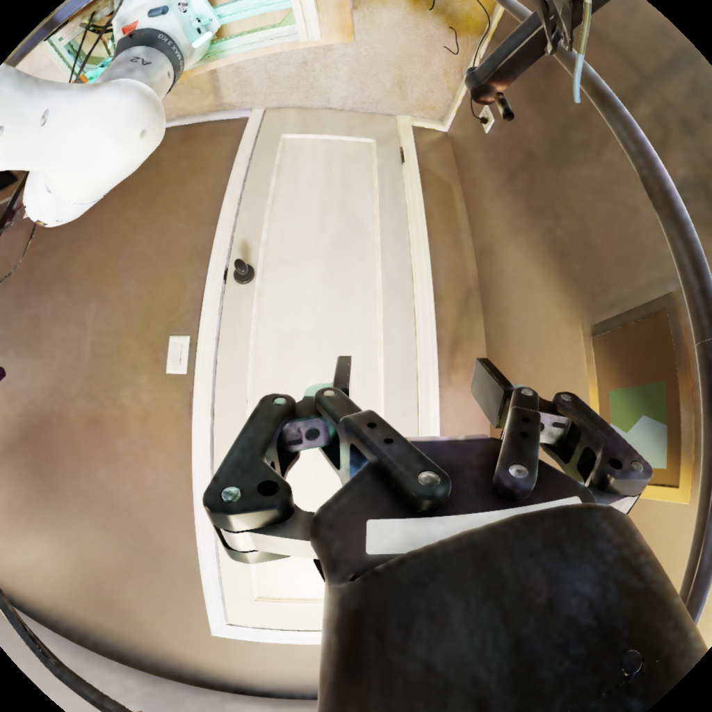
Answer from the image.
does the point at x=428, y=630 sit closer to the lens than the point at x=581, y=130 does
Yes
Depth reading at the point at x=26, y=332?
In this image, the depth of the point at x=26, y=332 is roughly 79.0 centimeters.
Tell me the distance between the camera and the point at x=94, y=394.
From the lens, the point at x=94, y=394 is about 80.1 centimeters away.
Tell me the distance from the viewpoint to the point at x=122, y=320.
The distance from the camera to the point at x=122, y=320 is 86.0 centimeters.
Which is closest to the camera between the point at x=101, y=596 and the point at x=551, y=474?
Of the point at x=101, y=596 and the point at x=551, y=474, the one in front from the camera's view is the point at x=551, y=474.
